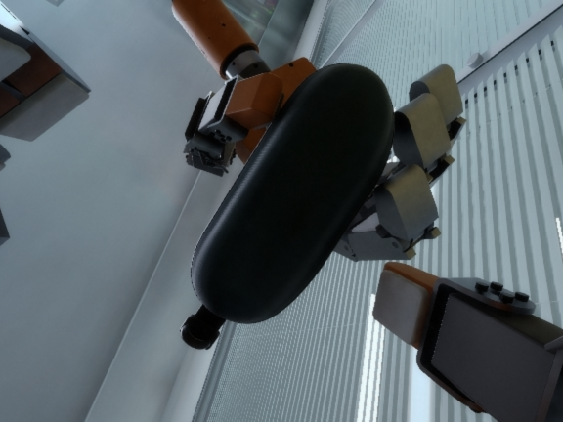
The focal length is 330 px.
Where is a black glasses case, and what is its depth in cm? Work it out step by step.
Pixel: (323, 149)
Opposite edges: (195, 348), (376, 74)
Apparent span = √((376 − 195)² + (348 − 74)²) = 328 px
Physical span ≈ 17.4 cm
Distance = focal length × physical span ÷ apparent span = 330 × 17.4 ÷ 328 = 17.5 cm
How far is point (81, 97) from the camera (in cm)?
11.7
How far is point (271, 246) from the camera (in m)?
0.17
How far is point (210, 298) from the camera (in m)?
0.18
